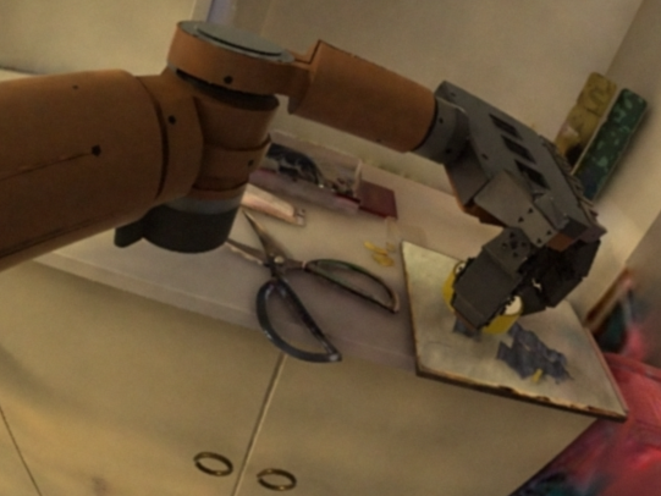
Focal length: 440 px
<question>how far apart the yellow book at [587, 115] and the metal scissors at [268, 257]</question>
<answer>17.3 inches</answer>
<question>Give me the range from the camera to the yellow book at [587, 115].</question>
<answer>19.5 inches</answer>
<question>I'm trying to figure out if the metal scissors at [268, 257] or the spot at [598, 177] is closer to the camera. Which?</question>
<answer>The metal scissors at [268, 257]</answer>
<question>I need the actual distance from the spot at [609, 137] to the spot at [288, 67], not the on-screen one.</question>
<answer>18.3 inches</answer>
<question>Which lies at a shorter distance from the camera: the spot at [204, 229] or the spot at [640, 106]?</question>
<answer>The spot at [204, 229]</answer>
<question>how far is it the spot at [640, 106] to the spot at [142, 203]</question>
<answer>22.8 inches</answer>
